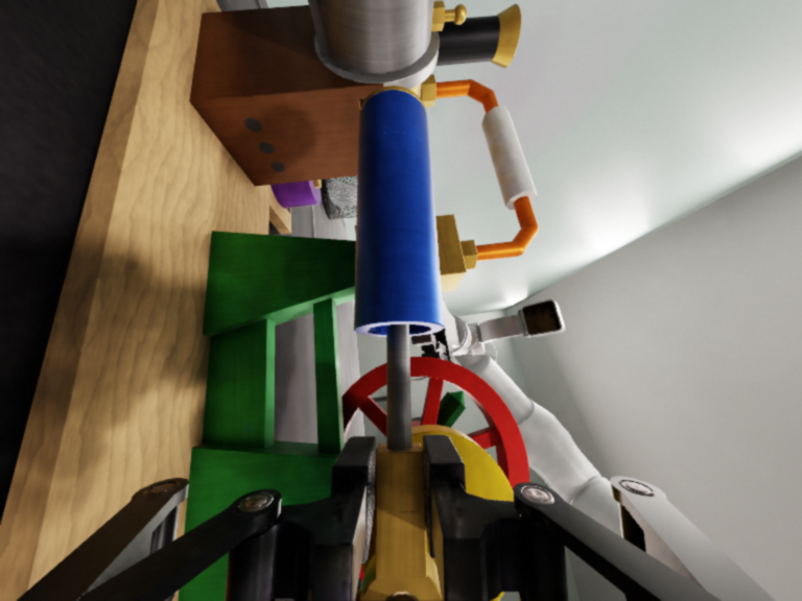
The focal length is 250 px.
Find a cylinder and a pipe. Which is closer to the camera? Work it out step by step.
Cylinder: at (392, 126), depth ≈ 8.5 cm
Pipe: at (504, 152), depth ≈ 13.9 cm
Comparison: 8.5 < 13.9
Answer: cylinder
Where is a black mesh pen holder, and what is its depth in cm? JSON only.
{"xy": [329, 209], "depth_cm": 43.9}
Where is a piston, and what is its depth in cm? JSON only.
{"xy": [395, 498], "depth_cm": 6.2}
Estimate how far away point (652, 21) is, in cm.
59.9
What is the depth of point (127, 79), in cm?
9.5
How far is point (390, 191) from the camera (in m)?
0.08
